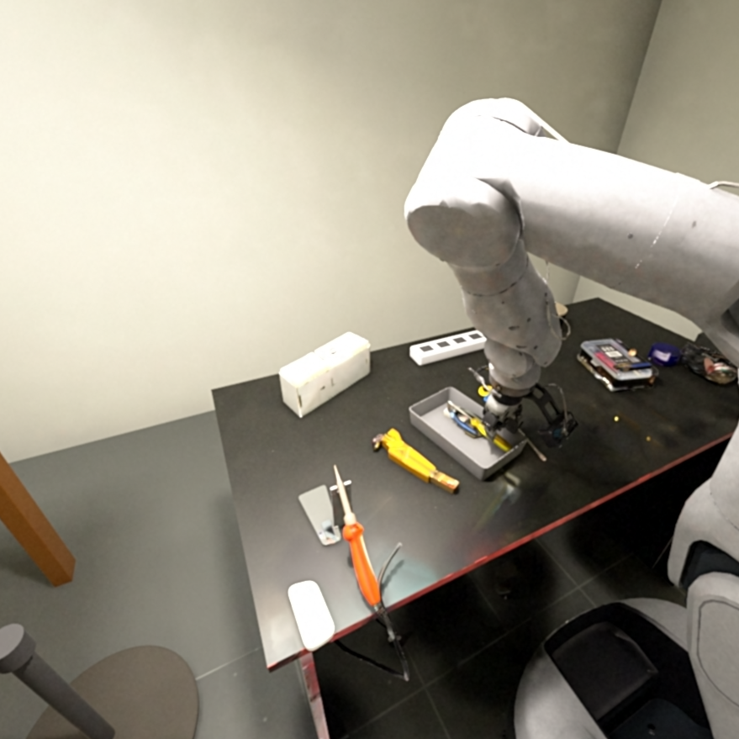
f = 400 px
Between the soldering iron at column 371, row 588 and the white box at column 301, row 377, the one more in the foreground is the soldering iron.
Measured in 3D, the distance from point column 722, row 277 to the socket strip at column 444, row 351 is 31 inches.
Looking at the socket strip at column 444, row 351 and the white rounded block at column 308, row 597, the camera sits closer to the white rounded block.
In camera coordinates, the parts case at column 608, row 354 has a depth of 39 inches.
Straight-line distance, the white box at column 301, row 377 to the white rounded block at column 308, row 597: 17 inches.
